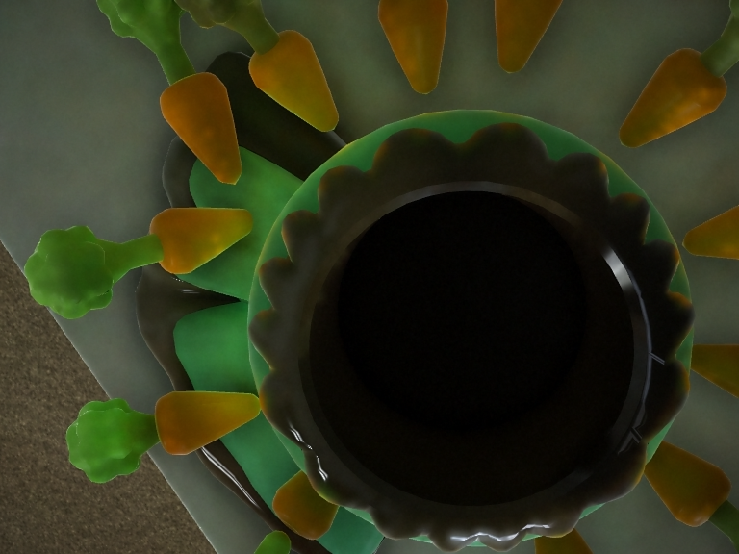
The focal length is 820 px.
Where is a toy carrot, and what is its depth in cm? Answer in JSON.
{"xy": [180, 418], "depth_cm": 20.6}
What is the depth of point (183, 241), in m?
0.195
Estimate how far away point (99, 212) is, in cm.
24.4
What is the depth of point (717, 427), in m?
0.239
